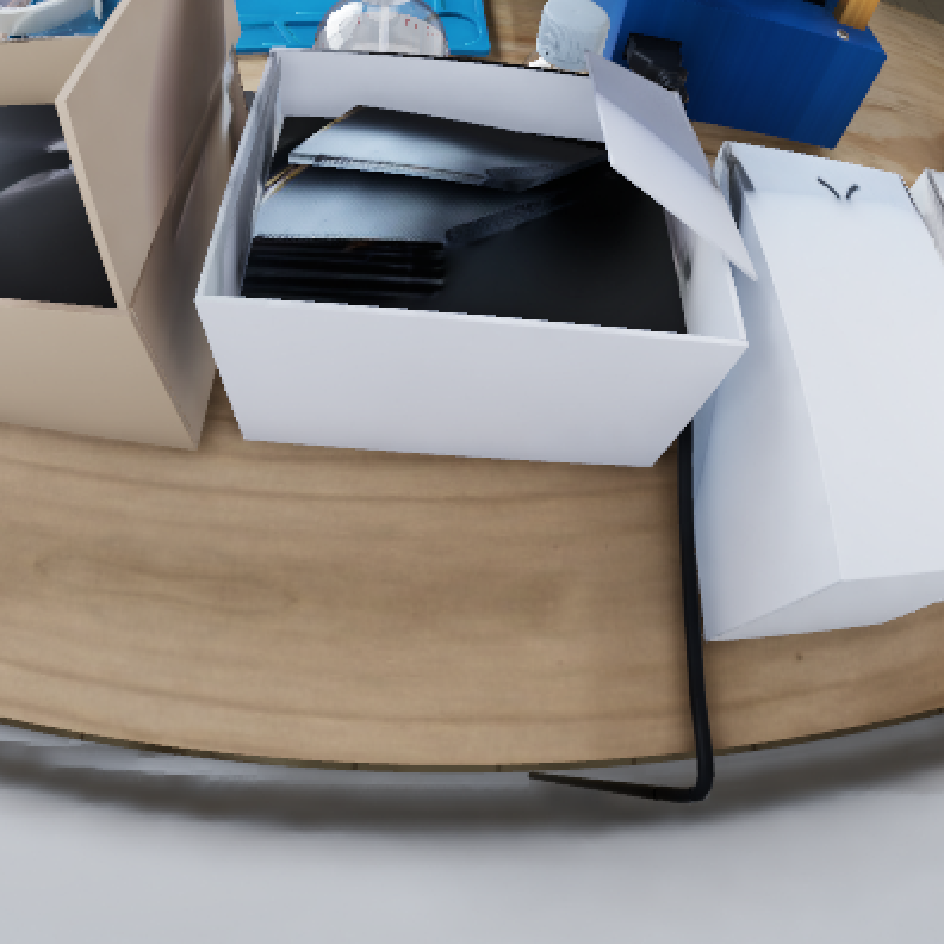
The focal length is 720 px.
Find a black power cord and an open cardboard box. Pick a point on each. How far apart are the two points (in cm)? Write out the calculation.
Black power cord: at (692, 616), depth ~ 25.9 cm
Open cardboard box: at (323, 396), depth ~ 25.9 cm
Offset in the image plane ~ 16.8 cm
Depth offset = 25.9 - 25.9 = 0.0 cm
Straight-line distance = sqrt(offset in the image plane**2 + depth offset**2) = sqrt(16.8**2 + 0.0**2) = 16.8 cm
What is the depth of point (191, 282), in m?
0.27
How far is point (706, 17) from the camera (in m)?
0.34
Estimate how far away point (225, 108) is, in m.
0.28
